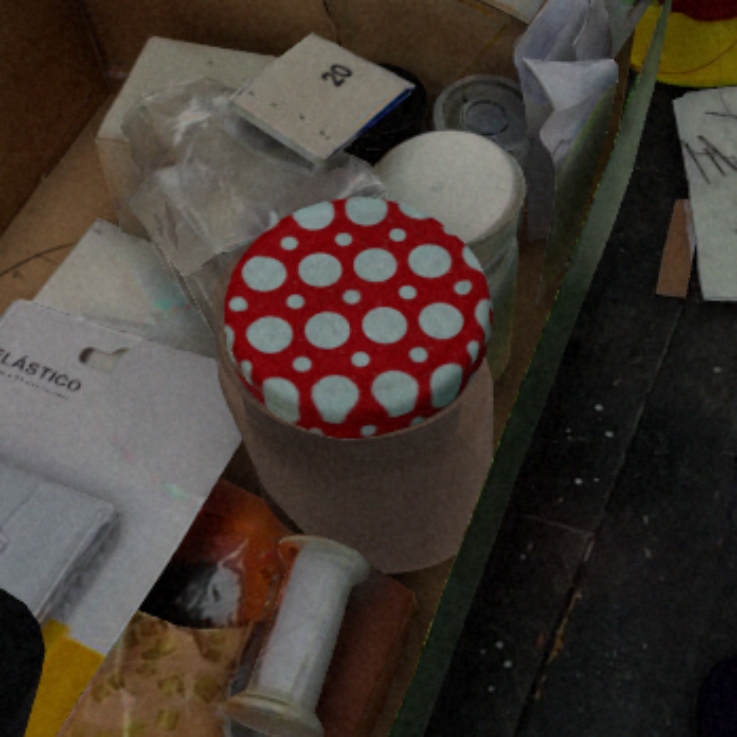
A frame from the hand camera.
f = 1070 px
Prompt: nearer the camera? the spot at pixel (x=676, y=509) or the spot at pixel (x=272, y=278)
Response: the spot at pixel (x=272, y=278)

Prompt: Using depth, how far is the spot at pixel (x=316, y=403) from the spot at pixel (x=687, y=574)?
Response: 0.138 meters

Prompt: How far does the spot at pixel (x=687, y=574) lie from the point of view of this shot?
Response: 0.301 meters

